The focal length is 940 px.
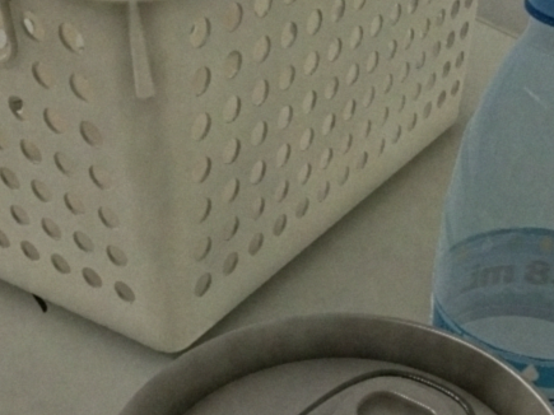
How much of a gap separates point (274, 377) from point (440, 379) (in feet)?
0.069

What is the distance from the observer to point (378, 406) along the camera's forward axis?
0.114 metres

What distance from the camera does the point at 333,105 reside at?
365 millimetres

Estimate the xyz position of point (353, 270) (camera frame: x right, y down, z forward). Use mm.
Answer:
(31, 26, 384)

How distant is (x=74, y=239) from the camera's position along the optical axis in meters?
0.333

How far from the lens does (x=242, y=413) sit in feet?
0.375

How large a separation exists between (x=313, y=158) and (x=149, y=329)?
0.299ft

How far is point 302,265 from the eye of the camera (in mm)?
388

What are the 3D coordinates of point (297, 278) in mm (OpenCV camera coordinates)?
(8, 29, 381)

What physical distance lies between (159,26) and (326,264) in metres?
0.151

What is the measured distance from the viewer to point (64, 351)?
347 millimetres

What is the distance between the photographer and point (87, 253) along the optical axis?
332 mm

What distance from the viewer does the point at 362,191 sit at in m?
0.419

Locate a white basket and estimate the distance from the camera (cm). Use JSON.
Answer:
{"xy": [187, 186], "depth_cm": 30.5}
